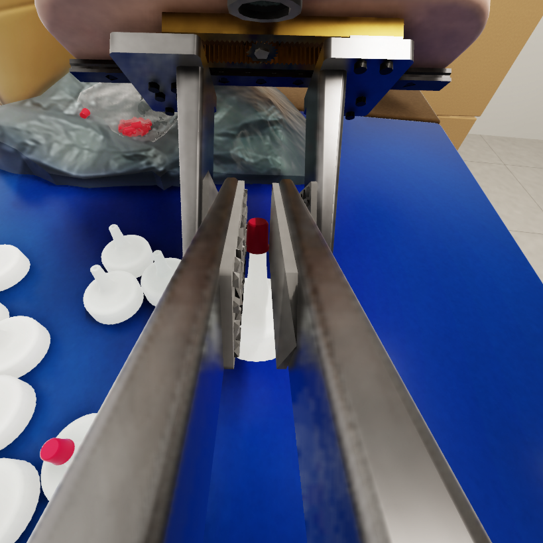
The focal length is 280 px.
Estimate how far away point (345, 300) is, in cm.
3.7
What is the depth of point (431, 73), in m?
0.109
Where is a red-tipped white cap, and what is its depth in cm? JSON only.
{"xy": [11, 504], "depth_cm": 10.9}
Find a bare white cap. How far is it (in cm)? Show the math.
Position in the image: (113, 288)
Opposite edges: (106, 324), (120, 270)
Size in pixels = sqrt((120 - 106)^2 + (324 - 270)^2) = 56 px
Actual size: about 3.4 cm
Distance = focal length * actual size / size in pixels = 280 * 3.4 / 56 = 17.0 cm
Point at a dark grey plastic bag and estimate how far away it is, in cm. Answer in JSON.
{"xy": [29, 124], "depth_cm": 27.0}
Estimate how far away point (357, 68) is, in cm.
8.4
